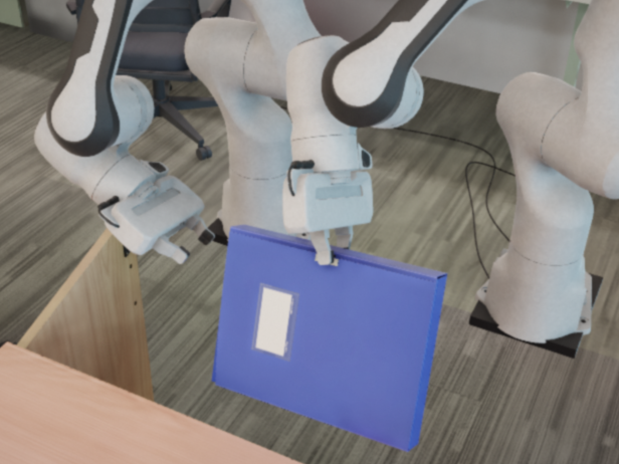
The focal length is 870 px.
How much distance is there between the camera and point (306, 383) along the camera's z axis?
3.932 ft

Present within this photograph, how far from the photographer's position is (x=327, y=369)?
1181 mm

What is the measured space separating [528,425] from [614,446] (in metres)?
0.231

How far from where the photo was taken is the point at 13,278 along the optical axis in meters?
2.893

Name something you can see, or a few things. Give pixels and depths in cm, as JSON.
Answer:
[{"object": "blue folder", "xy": [298, 352], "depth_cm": 120.0}]

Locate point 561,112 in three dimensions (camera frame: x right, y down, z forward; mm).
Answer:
(340, -161, 1180)

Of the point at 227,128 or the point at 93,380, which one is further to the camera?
the point at 227,128

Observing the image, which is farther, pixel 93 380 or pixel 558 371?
pixel 558 371

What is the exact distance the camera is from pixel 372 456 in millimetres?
2313

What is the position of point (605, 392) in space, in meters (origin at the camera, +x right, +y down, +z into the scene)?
(0.854, 0.462, 2.520)

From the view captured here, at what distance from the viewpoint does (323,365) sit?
1184 millimetres

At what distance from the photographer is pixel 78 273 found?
1.532m

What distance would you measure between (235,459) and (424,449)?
4.127 feet

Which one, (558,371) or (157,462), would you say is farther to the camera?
(558,371)

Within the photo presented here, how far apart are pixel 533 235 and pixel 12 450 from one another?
2.591 feet

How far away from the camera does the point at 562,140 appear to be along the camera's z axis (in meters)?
1.169

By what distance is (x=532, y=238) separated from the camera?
4.200ft

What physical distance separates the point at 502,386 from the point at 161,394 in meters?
0.983
